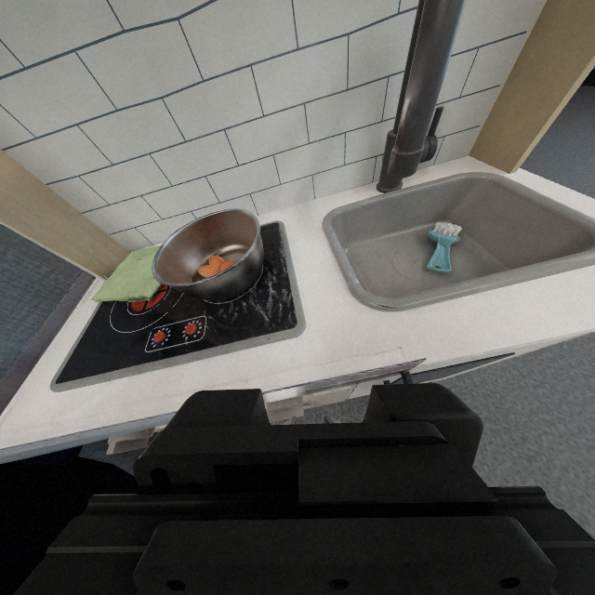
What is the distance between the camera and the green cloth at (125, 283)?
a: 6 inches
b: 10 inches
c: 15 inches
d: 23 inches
b
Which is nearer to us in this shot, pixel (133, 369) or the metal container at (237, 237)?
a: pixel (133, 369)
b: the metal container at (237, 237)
a
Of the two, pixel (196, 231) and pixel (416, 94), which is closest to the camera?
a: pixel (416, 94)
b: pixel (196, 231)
a
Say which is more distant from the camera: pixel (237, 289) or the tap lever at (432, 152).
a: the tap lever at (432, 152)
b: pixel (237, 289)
a
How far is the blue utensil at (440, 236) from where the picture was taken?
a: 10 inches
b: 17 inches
a
